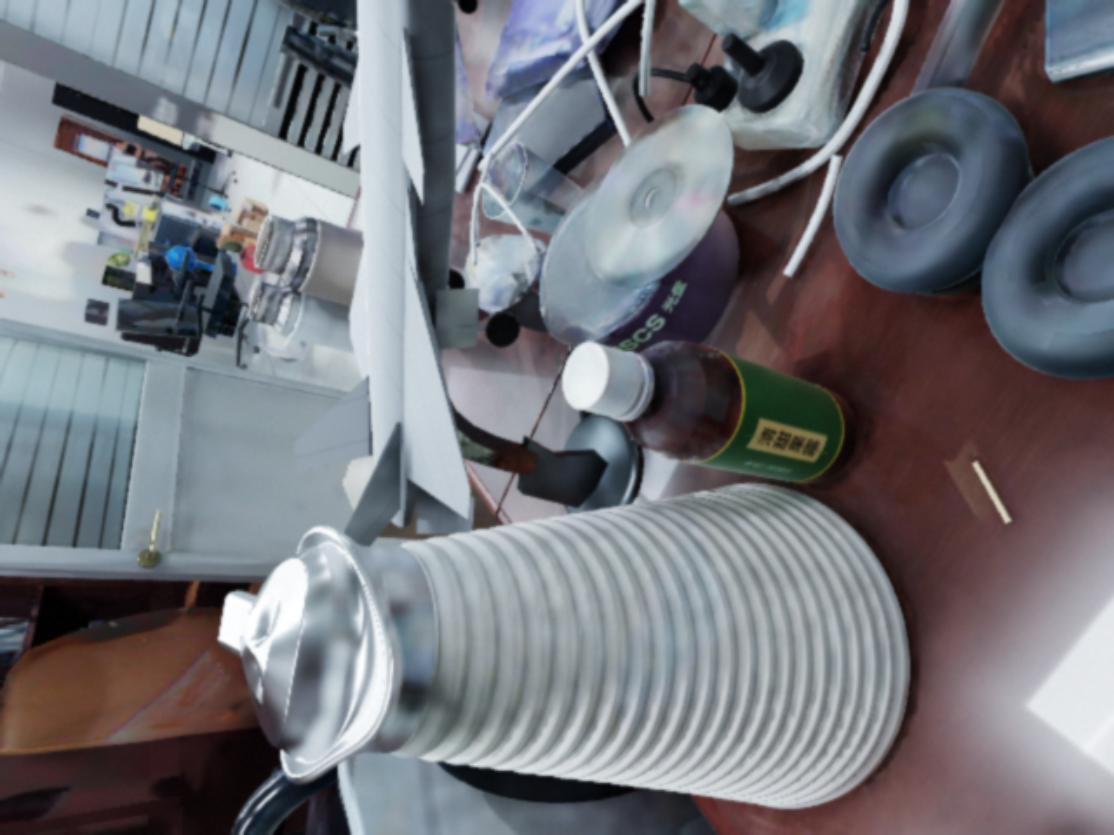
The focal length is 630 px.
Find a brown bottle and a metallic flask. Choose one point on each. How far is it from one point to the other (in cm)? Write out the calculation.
Brown bottle: at (785, 430), depth ≈ 29.9 cm
Metallic flask: at (317, 267), depth ≈ 60.3 cm
Gap across the image ≈ 36.8 cm
Depth gap = 60.3 - 29.9 = 30.4 cm
Straight-line distance = √(gap across the image² + depth gap²) = √(36.8² + 30.4²) = 47.7 cm
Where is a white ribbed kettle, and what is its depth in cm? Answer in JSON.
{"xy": [634, 616], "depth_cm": 24.0}
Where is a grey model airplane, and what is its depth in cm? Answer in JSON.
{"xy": [423, 317], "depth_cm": 31.8}
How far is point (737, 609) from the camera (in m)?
0.263
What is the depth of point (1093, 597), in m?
0.255
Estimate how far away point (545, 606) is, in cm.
22.6
